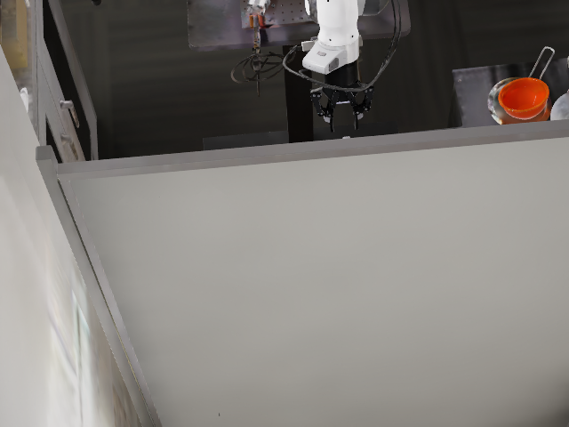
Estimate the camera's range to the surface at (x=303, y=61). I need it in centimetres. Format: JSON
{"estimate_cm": 258}
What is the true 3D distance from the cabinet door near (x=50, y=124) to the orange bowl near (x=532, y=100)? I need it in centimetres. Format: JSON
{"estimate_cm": 122}
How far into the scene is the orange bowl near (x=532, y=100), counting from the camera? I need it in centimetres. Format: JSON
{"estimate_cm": 267}
